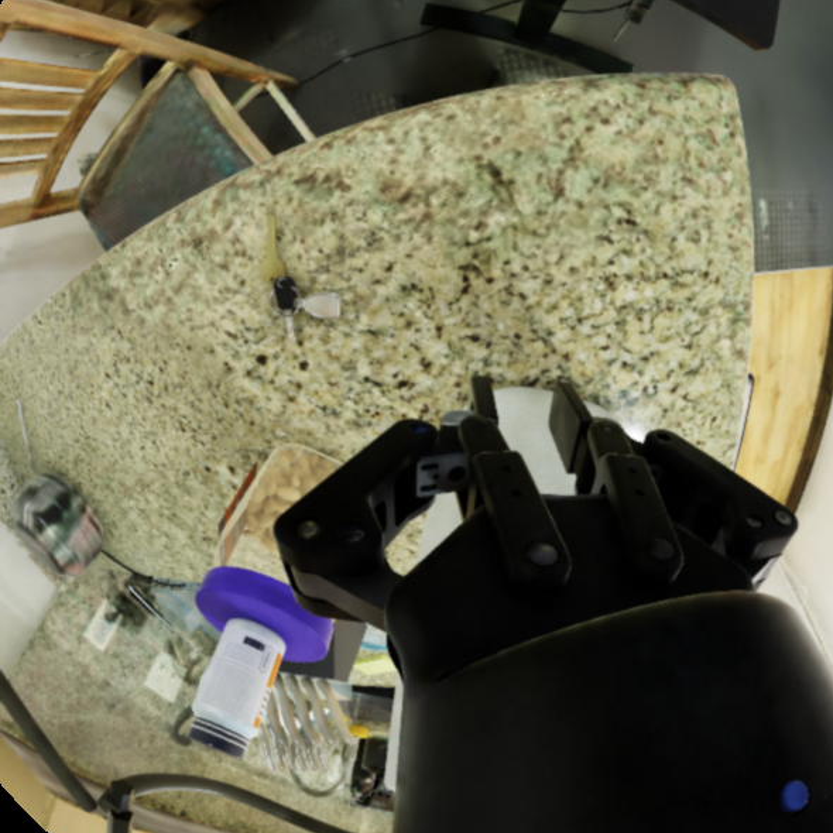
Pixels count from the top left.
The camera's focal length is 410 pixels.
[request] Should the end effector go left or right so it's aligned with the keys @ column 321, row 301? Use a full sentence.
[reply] In this image, the keys @ column 321, row 301 sits on the gripper's left.
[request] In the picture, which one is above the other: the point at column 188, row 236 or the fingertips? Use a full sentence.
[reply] In the picture, the point at column 188, row 236 is above the fingertips.
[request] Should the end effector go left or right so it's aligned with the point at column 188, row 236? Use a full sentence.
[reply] In this image, the point at column 188, row 236 sits on the gripper's left.
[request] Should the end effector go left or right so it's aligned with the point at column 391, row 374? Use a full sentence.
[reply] In this image, the point at column 391, row 374 sits on the gripper's left.
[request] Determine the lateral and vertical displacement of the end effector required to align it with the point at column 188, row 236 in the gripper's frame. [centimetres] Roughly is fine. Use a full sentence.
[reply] To center the point at column 188, row 236 on the tool axis, the gripper moves 25 cm left and 8 cm up.
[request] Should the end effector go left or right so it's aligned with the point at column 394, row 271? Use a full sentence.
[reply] In this image, the point at column 394, row 271 sits on the gripper's left.
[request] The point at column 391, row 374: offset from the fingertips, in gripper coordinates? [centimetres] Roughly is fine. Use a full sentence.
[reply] The TCP reaches the point at column 391, row 374 after a tool-frame translation of 8 cm left, 5 cm down and 16 cm forward.
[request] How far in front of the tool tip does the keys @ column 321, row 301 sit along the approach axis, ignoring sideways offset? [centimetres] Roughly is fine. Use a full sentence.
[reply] Along the gripper's pointing direction, the keys @ column 321, row 301 lies ahead of the fingertips by 15 cm.
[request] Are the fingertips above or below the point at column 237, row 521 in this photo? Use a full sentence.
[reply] In the photo, the fingertips are above the point at column 237, row 521.
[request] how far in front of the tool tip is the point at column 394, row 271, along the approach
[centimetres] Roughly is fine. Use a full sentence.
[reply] In the pointing direction, the distance still to close between the jaws and the point at column 394, row 271 is 15 cm.
